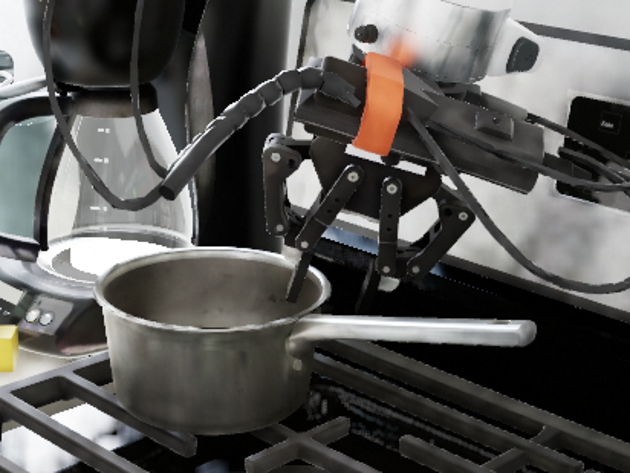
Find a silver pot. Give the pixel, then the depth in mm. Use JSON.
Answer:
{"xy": [202, 375], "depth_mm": 796}

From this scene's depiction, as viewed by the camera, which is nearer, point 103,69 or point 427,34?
point 427,34

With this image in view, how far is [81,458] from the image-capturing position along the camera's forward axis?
2.654 feet

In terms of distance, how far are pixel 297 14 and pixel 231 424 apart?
20.12 inches

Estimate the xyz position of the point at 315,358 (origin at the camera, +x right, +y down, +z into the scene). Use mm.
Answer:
(1, 88, 942)

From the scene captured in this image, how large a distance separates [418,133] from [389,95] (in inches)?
1.00

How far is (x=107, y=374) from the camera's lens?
36.58 inches

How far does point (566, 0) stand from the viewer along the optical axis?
1000mm

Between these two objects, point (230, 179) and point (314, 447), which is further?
point (230, 179)

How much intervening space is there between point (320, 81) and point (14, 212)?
2.062 ft

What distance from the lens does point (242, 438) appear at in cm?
95.2

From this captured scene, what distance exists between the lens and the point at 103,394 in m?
0.876

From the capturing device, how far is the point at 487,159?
0.696m

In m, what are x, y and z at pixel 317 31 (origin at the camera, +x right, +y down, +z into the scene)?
(0.002, -0.156, 0.994)

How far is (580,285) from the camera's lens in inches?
27.01

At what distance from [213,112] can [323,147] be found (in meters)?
0.254

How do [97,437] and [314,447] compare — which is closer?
[314,447]

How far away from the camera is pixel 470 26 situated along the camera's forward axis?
72.8 centimetres
